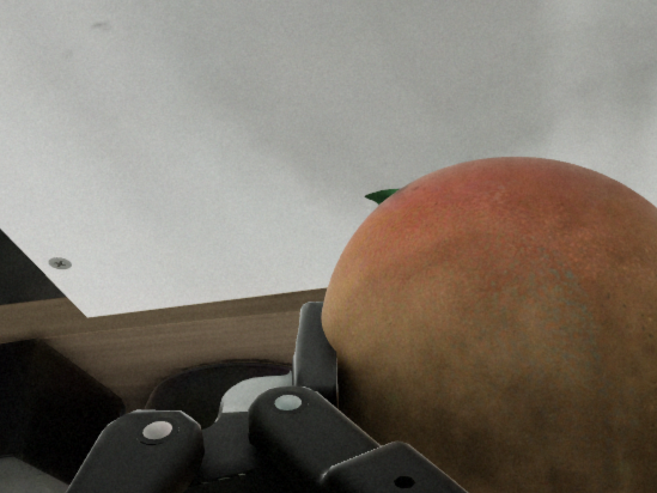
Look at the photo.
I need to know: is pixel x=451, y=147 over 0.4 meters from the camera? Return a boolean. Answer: false
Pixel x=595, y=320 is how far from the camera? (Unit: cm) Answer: 12 centimeters
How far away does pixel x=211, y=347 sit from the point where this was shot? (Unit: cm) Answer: 51 centimeters
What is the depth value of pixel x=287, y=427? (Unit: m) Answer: 0.11 meters
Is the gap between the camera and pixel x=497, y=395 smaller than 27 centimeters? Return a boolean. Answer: true
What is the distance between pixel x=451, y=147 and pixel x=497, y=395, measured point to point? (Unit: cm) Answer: 13 centimeters
